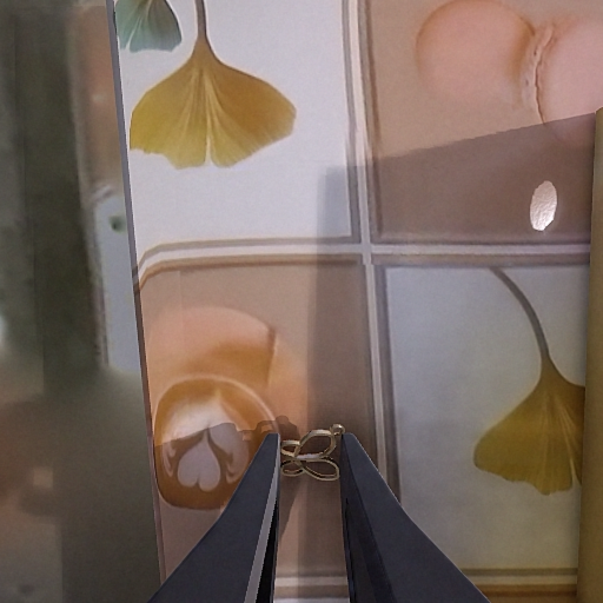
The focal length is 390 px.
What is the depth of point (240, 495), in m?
0.07
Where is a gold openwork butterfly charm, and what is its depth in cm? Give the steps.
Location: (311, 458)
Edges: (280, 452), (330, 452)
Apparent size = 330 − 280 = 50 px
Actual size ≈ 1.3 cm
Distance from the camera = focal length × actual size ÷ apparent size = 390 × 1.3 ÷ 50 = 10.1 cm
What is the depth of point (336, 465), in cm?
10.7
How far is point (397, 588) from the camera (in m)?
0.05
